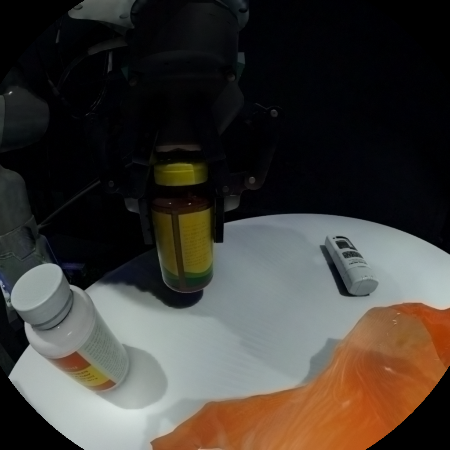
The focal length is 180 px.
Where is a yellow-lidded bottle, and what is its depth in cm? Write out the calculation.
Location: (176, 253)
Endpoints: (155, 239), (213, 236)
Size in the image = sqrt((213 - 155)^2 + (239 - 236)^2) = 58 px
Physical size: about 4.5 cm
Distance from the camera = focal length * physical size / size in the image = 180 * 4.5 / 58 = 14.0 cm
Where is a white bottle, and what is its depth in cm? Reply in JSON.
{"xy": [88, 350], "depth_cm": 6.4}
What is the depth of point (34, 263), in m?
0.199
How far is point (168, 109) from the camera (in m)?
0.095
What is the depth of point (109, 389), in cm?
7.5
